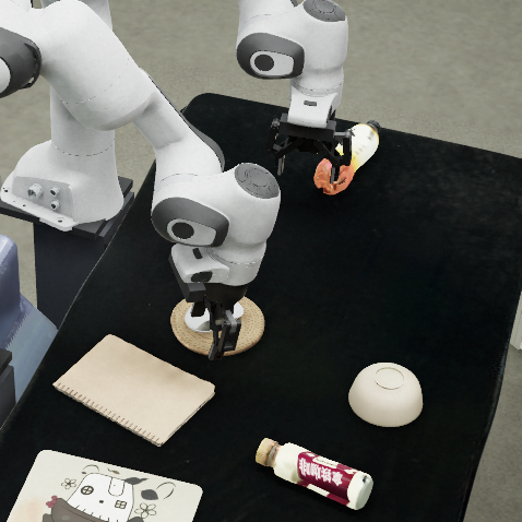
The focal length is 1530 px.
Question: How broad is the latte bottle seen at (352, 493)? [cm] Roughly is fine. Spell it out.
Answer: Five centimetres.

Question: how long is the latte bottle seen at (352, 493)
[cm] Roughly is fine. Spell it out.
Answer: Sixteen centimetres.

